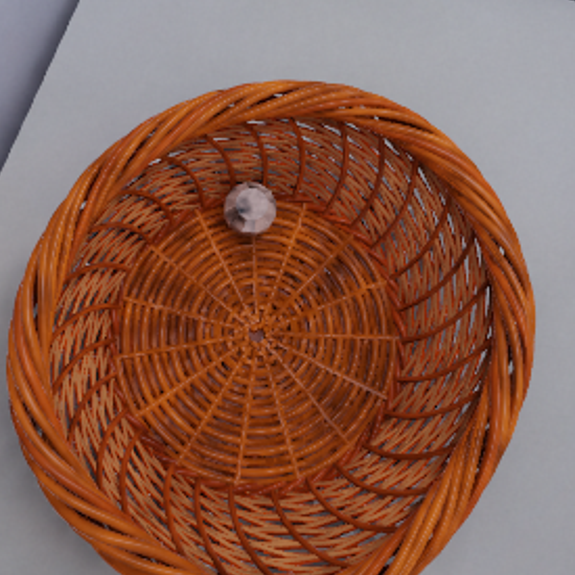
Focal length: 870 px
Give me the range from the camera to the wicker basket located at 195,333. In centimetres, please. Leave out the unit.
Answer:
52.5
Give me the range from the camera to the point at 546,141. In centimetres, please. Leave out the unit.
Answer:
59.7
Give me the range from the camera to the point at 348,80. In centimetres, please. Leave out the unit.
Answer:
58.6
